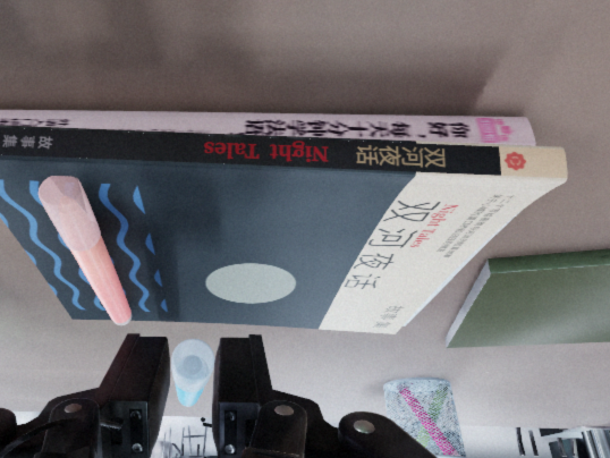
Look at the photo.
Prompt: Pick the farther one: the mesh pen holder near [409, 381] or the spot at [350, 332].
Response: the mesh pen holder near [409, 381]

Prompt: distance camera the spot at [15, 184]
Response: 15.9 centimetres

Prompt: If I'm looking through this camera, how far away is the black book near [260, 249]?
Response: 21.7 centimetres

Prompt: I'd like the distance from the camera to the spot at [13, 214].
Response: 17.8 centimetres

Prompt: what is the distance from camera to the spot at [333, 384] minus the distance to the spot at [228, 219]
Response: 46.3 centimetres

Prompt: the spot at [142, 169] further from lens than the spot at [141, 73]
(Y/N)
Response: N

